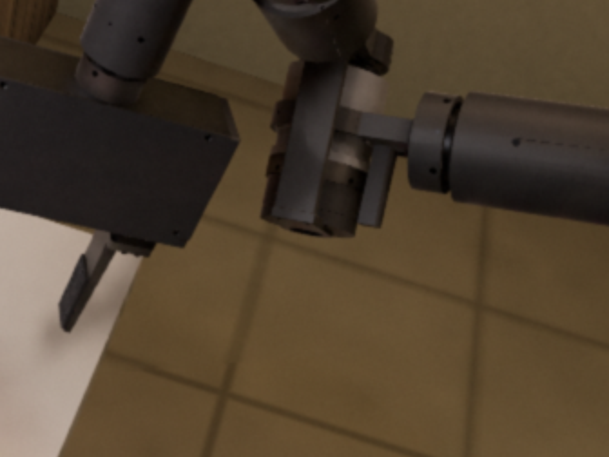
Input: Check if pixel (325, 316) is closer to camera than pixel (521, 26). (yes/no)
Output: Yes
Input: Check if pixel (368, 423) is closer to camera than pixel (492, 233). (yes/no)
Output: Yes
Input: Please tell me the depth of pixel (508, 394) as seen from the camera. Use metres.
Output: 2.24
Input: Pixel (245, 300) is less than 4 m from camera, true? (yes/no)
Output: Yes
